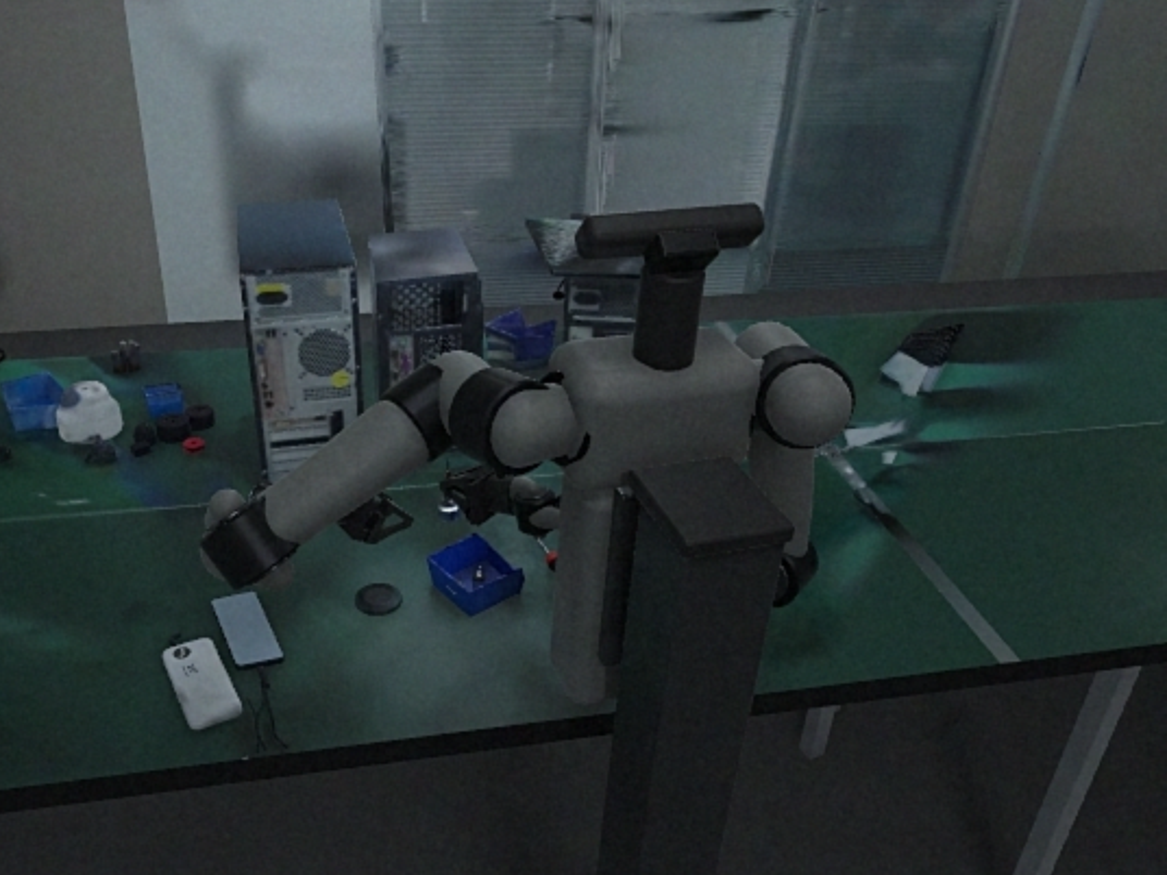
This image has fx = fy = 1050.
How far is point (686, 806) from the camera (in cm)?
109.9
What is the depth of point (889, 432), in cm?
205.5
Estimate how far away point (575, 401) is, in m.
1.001
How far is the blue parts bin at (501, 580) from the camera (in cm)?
167.7
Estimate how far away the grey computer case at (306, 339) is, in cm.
168.2
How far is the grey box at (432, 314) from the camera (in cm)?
185.4
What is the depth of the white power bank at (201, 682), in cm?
132.2
